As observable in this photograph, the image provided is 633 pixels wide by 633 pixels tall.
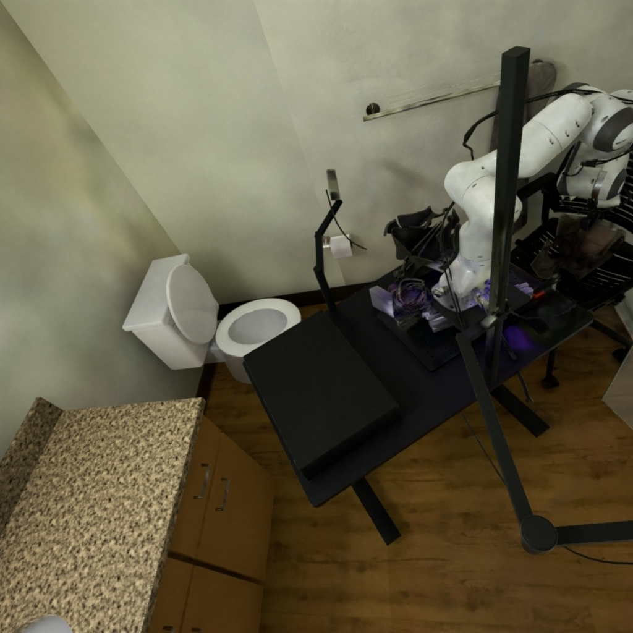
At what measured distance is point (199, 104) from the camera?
163.1cm

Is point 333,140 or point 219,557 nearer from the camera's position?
point 219,557

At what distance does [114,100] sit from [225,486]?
1598 millimetres

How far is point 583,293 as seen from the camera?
1.543m

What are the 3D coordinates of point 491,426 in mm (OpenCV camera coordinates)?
(339, 212, 762)

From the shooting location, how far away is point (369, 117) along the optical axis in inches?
61.35

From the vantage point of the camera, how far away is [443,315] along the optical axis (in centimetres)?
126.0

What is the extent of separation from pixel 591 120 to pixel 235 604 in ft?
5.790

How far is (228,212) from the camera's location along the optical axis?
2048 millimetres

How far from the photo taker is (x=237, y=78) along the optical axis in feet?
5.075

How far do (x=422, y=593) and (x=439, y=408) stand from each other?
0.854 m

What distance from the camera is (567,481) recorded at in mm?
1576

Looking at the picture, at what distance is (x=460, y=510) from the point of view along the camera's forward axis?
161.6cm

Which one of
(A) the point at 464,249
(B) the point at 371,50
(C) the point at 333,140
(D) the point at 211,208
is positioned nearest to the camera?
(A) the point at 464,249

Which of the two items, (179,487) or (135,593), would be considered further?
(179,487)

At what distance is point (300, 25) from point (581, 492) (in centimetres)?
204.8

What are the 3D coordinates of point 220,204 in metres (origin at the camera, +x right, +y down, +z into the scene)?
(-0.487, -0.572, 2.009)
